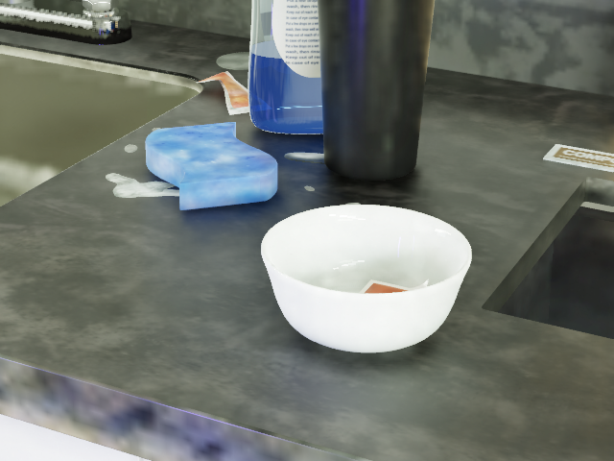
I wonder if the black cup located at (367, 103) is further away from the camera than the white bowl located at (306, 251). (Y/N) Y
I wonder if the blue sponge located at (205, 177) is further away from the camera than the spot at pixel (89, 131). (Y/N) N
I wonder if the spot at pixel (213, 445) is further away from the camera than the spot at pixel (384, 245). (Y/N) N
